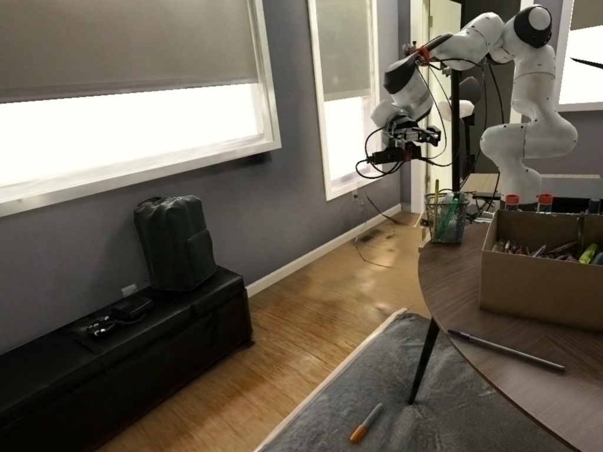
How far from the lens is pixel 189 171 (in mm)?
2106

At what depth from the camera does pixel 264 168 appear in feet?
8.230

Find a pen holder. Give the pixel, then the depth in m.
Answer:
[444, 240], 0.872 m

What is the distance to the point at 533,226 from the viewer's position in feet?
2.327

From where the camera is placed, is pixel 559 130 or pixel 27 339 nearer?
pixel 559 130

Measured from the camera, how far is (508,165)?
1.096 metres

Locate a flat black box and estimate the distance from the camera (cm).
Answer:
(136, 309), 164.0 cm

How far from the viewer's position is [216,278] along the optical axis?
1939mm

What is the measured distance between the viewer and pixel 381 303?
227.5 cm

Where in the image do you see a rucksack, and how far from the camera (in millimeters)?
[168, 226], 1719 millimeters

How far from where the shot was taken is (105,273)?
5.989 ft

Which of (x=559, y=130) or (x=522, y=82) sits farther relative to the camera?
(x=522, y=82)

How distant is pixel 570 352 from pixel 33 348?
72.96 inches

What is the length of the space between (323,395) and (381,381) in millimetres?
192

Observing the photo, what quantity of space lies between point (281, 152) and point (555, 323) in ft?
7.435

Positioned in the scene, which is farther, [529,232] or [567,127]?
[567,127]

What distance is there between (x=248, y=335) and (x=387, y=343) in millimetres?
1051

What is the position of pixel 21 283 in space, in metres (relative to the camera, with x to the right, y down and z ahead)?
(-1.280, 0.265, 1.579)

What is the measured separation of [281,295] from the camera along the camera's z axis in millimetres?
2519

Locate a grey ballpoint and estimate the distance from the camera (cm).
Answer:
(539, 360), 46.4 cm

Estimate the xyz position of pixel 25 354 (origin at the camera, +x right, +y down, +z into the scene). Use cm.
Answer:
(-115.6, 53.8, 144.4)
